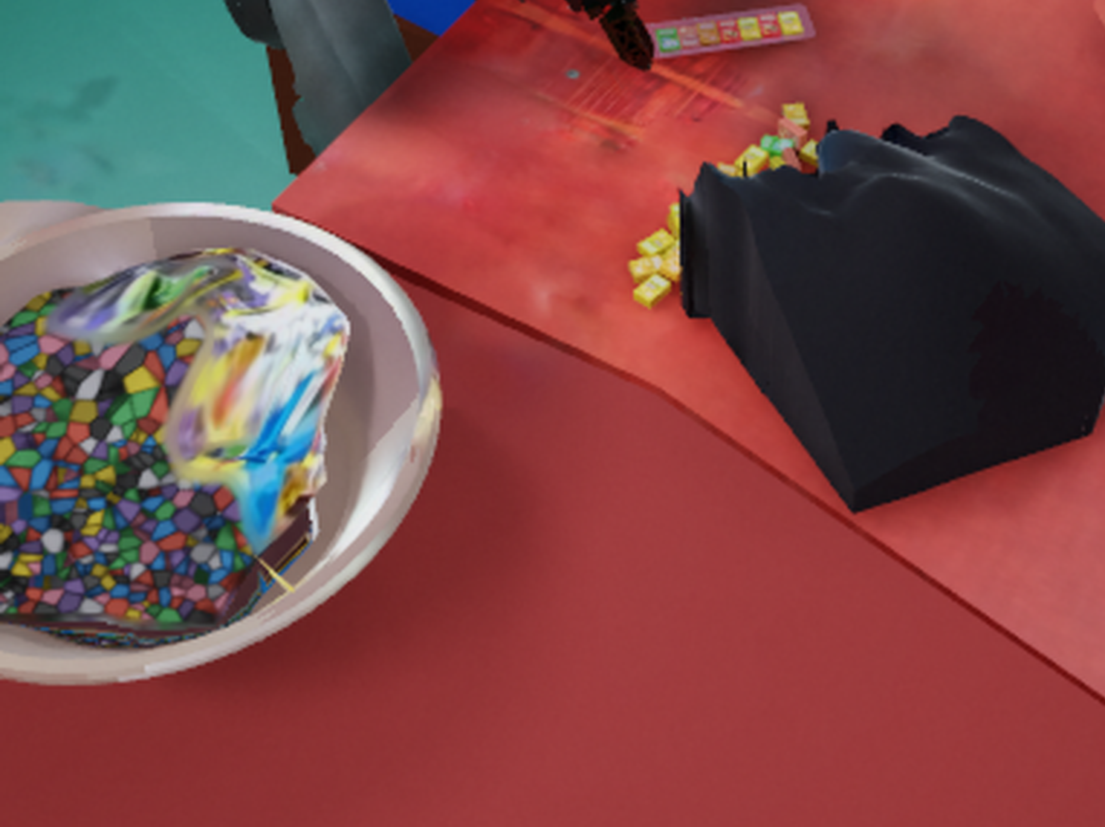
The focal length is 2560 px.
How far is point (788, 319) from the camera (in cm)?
177.2
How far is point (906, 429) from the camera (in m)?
1.76
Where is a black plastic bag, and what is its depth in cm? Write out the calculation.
Location: (935, 261)
Edges: (864, 133), (979, 471)
Size in pixels = √((979 - 864)² + (471 - 133)²) = 357 px
True size ≈ 26.7 cm
Distance = focal length · true size / size in pixels = 2560 · 26.7 / 357 = 191.5 cm
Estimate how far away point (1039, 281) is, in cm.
181.5
